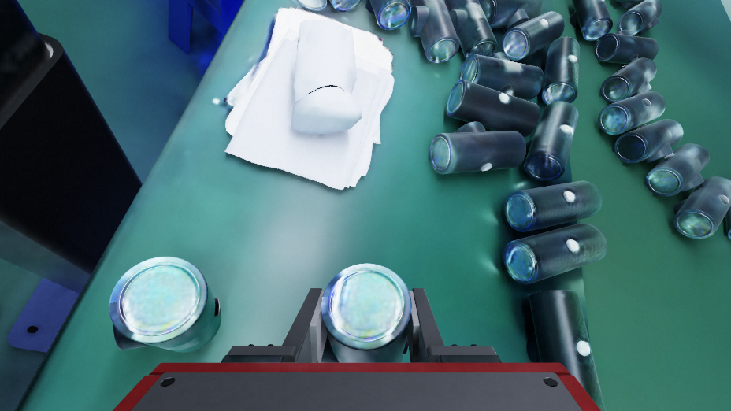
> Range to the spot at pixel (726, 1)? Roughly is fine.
About 98 cm.
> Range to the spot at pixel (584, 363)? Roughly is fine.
About 32 cm.
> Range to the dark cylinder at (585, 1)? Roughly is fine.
About 63 cm.
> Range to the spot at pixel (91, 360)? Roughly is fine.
About 27 cm.
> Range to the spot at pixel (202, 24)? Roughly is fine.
About 140 cm.
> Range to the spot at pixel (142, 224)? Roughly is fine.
About 32 cm.
